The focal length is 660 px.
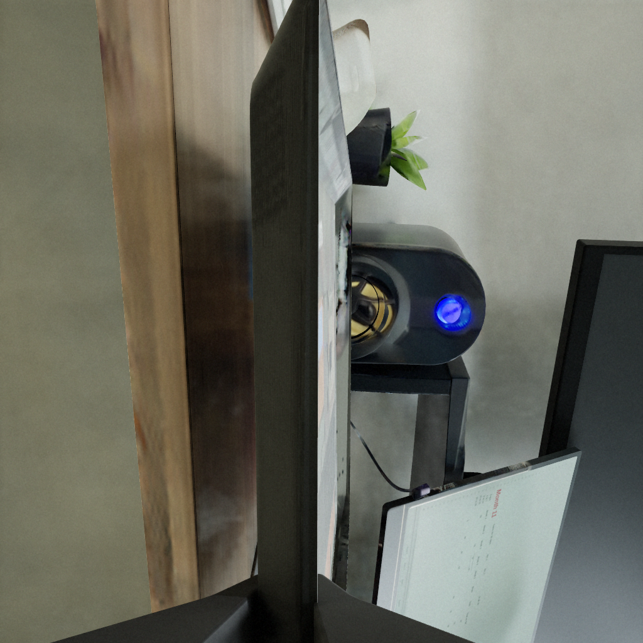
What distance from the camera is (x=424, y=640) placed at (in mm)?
78

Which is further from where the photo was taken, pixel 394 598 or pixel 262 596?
pixel 394 598

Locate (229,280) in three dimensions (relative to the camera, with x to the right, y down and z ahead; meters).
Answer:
(-0.037, -0.017, 0.266)

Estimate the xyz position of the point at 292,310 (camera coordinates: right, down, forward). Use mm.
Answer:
(-5, -2, 103)

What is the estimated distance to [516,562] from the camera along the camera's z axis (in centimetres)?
74.2

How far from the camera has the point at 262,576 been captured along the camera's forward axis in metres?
0.118

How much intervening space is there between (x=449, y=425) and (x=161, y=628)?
1.915 feet

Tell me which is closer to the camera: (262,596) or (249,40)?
(262,596)

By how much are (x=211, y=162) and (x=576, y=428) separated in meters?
0.616

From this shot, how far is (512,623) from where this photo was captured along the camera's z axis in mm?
790

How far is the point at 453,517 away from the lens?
0.657 meters

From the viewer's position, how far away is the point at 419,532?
0.641m

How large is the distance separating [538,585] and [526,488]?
6.61 inches

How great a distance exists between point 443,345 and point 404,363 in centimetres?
4.1

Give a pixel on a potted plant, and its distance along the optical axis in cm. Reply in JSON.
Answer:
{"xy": [376, 152], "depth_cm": 66.0}

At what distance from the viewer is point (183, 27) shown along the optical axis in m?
0.176

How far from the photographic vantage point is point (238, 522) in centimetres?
32.2

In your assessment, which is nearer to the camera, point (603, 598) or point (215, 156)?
point (215, 156)
